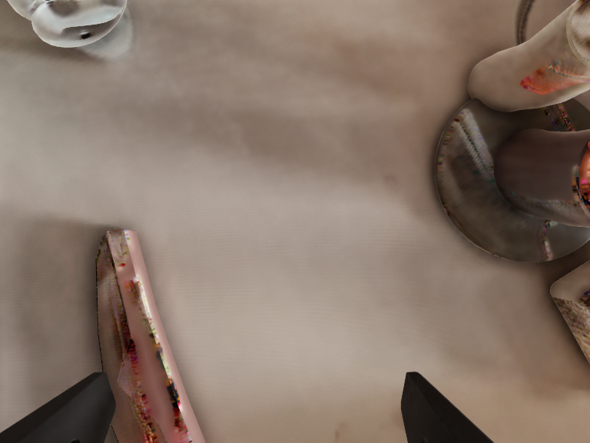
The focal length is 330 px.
For the fingers to line up with the small whitish cylinder, the hand should shift 4 in to the right.
The lateral shift required before the jaws line up with the spot at pixel (x=520, y=112) is 5 in to the right.
The arm's lateral step to align the jaws with the spot at pixel (x=581, y=338) is 6 in to the right.
In the gripper's forward direction, the gap from the tips to the spot at pixel (x=520, y=112) measures 4 in.
Distance from the fingertips to the spot at pixel (x=561, y=288): 6 in.
Seen from the camera, the small whitish cylinder lies at a depth of 4 in.
